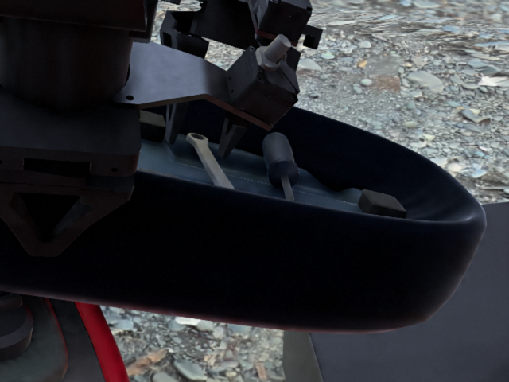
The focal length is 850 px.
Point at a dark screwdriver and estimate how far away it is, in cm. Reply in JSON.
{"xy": [281, 150], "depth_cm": 59.1}
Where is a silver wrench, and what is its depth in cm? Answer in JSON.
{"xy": [210, 161], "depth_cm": 57.1}
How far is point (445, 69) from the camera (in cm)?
191.3
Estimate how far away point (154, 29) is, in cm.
204.0
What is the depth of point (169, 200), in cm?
42.5
